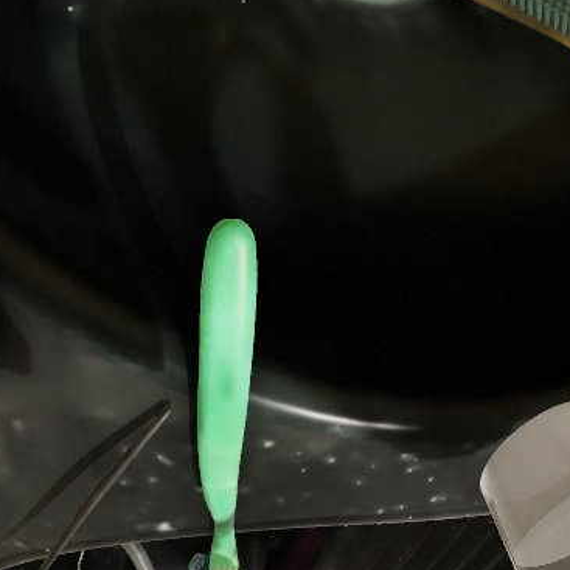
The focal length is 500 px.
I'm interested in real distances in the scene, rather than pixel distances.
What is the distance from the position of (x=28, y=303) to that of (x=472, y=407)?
0.504ft

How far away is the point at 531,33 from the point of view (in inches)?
10.32

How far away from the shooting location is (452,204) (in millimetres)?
259

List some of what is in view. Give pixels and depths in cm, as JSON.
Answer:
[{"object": "grey hose", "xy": [143, 569], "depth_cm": 41.8}, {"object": "green brush", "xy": [229, 250], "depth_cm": 11.5}]

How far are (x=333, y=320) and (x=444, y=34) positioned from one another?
0.644 ft

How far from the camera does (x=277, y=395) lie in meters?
0.152

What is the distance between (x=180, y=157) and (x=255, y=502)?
14.6cm

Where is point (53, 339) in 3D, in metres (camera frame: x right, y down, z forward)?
(-0.065, 0.015, 0.129)

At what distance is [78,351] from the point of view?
132mm

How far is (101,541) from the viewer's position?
0.181 metres

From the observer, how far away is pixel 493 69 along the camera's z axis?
26.8 cm

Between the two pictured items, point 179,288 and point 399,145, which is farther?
point 399,145

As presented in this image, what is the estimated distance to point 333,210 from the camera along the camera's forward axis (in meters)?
0.241

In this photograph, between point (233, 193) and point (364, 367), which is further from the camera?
point (233, 193)

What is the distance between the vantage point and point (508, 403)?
17.7 centimetres

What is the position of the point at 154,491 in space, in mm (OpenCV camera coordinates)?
(-46, 75, 166)

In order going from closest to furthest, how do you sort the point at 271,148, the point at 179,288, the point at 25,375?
the point at 25,375 → the point at 179,288 → the point at 271,148

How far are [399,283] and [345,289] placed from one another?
3.1cm
